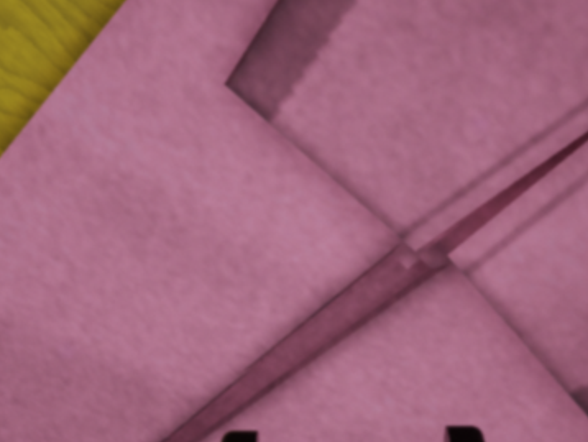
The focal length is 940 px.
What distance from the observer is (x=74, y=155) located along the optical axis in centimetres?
24.0

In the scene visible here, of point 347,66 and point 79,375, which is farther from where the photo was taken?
point 79,375

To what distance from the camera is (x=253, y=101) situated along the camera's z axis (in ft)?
0.704

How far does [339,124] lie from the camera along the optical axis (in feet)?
0.694

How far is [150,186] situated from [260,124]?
36 mm

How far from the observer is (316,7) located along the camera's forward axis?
20.0 cm

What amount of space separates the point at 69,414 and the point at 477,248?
138 millimetres

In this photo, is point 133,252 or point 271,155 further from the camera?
point 133,252

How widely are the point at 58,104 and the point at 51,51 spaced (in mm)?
14

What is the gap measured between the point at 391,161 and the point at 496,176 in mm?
24

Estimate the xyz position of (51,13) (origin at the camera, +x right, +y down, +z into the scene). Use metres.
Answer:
(-0.059, -0.051, 0.234)

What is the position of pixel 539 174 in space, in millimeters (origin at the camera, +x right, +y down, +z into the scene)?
(55, -10, 210)

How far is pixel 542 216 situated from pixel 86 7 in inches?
4.71

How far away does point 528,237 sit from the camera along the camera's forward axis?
0.695 ft

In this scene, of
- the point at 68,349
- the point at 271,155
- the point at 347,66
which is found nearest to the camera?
the point at 347,66

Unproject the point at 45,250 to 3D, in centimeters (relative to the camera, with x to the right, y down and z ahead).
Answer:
(-6.7, 0.8, 25.8)

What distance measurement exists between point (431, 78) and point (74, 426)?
15.8cm

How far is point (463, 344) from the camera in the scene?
0.770 ft

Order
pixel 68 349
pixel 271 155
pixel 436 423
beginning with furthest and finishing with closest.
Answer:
pixel 68 349 → pixel 436 423 → pixel 271 155

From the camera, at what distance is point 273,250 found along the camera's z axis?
23.7 centimetres

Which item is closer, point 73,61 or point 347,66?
point 347,66

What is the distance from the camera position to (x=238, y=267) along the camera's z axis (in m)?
0.243

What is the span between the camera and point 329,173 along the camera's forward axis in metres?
0.218
